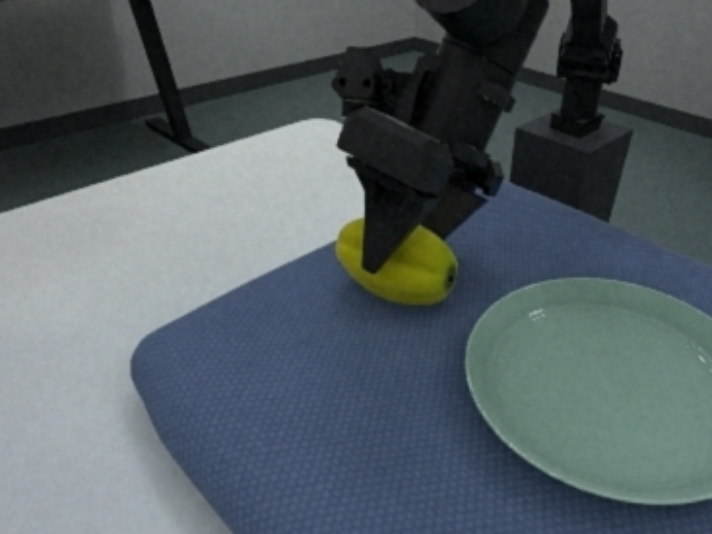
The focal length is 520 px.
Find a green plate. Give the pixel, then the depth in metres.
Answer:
(538,369), 0.339 metres

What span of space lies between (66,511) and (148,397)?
0.277 feet

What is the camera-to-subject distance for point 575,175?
0.796 meters

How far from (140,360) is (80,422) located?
69 mm

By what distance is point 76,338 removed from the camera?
49.9 centimetres

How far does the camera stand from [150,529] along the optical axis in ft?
1.103

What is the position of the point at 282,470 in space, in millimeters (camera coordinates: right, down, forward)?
(-42, 120, 303)

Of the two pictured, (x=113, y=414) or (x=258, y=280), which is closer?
(x=113, y=414)

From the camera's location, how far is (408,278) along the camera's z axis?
38.0 centimetres

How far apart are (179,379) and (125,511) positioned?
90mm

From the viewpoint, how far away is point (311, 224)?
63.6cm

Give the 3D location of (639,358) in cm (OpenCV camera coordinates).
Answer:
(20.4, 6.5, 33.8)

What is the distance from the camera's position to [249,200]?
2.269 feet

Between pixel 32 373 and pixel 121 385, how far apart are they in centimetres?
7.7

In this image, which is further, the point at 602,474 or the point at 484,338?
the point at 484,338

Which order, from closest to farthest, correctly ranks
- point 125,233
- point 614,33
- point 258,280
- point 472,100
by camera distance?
point 472,100 < point 258,280 < point 125,233 < point 614,33

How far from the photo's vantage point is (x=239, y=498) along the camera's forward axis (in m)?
0.300

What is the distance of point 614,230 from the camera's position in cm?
49.0
